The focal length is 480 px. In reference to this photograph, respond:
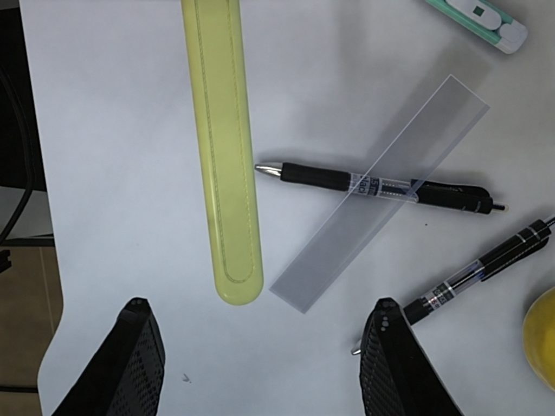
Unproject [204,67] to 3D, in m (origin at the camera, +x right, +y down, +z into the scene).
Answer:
(-0.019, -0.036, 0.125)

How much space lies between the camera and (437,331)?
30.5 centimetres

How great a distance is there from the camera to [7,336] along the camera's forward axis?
3.676 feet

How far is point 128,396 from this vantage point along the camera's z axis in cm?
9.2

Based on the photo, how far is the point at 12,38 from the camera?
2.442 feet

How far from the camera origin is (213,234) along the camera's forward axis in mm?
136

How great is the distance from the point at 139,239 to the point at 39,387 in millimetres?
123

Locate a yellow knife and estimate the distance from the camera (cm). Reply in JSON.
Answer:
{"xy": [218, 106], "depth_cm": 12.8}

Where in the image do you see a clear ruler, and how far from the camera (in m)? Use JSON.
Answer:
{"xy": [452, 101], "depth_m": 0.253}

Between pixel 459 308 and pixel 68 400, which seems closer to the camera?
pixel 68 400

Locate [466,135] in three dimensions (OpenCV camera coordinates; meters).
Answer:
(0.109, -0.042, 0.278)

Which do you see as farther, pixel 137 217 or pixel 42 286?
pixel 42 286

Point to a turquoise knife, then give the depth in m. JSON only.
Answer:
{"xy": [504, 36], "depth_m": 0.253}

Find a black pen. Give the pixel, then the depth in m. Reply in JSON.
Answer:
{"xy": [434, 298], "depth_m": 0.288}

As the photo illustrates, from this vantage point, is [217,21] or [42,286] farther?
[42,286]

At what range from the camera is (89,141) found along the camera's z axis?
27.9cm

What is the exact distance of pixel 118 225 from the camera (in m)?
0.290

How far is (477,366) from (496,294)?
0.163 feet

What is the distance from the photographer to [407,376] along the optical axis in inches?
3.36

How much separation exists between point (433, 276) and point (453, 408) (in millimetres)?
228

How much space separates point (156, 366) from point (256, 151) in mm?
185
